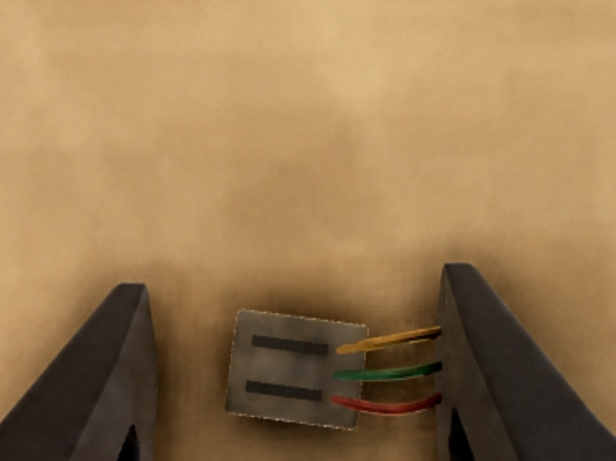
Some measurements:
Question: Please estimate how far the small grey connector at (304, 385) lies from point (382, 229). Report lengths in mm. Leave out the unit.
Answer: 22

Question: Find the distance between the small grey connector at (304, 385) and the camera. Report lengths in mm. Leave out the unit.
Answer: 111

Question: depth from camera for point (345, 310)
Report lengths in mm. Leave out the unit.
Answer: 121

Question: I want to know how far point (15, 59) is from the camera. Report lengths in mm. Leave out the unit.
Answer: 125

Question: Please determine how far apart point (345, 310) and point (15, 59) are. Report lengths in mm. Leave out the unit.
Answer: 48

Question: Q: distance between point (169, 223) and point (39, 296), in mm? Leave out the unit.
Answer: 17

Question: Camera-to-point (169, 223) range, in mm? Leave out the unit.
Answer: 123

